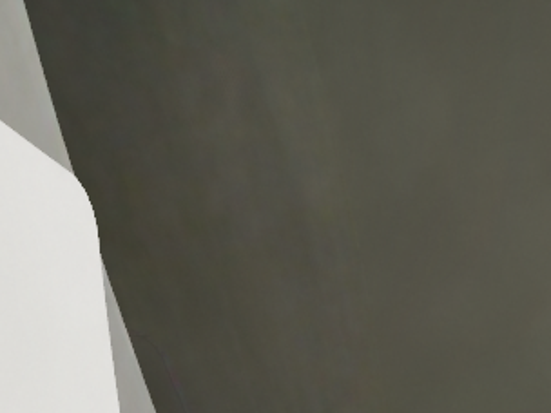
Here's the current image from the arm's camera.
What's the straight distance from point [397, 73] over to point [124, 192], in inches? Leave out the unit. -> 15.1
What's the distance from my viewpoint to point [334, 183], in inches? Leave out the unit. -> 27.4
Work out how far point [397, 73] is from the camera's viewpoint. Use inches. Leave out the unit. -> 26.0
